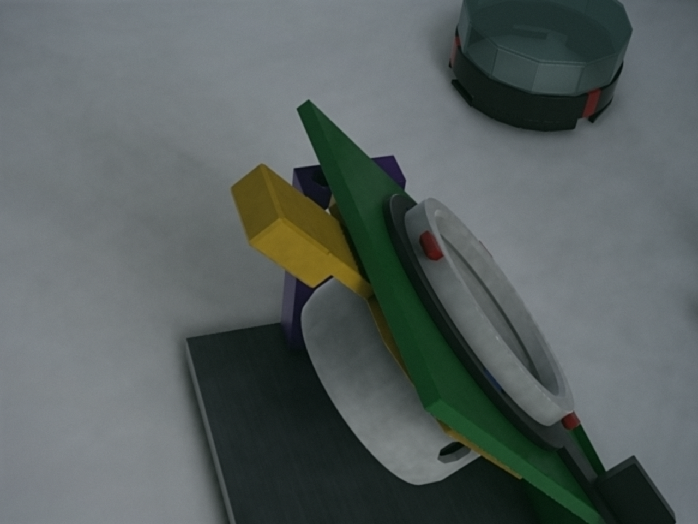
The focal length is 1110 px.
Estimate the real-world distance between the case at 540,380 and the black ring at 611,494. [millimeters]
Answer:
Estimated: 42mm.
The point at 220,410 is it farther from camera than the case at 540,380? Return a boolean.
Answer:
True
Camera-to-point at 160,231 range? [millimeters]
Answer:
It's about 495mm away.
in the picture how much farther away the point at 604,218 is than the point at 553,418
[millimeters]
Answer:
About 202mm.
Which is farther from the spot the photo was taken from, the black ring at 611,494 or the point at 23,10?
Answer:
The point at 23,10, by depth.
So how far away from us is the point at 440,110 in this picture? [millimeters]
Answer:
Approximately 574mm.
